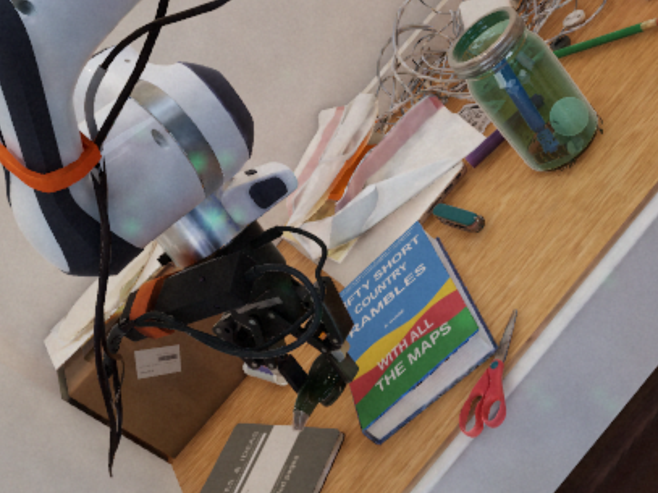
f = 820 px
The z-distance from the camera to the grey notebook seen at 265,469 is ninety-three centimetres.
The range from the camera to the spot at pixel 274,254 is seventy-four centimetres.
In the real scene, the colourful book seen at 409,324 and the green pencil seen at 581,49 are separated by forty-three centimetres, point to point.
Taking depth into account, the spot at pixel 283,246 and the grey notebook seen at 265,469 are forty-four centimetres apart.
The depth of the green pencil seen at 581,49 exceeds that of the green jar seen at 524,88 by nineteen centimetres.
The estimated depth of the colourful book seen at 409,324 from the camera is eighty-six centimetres.
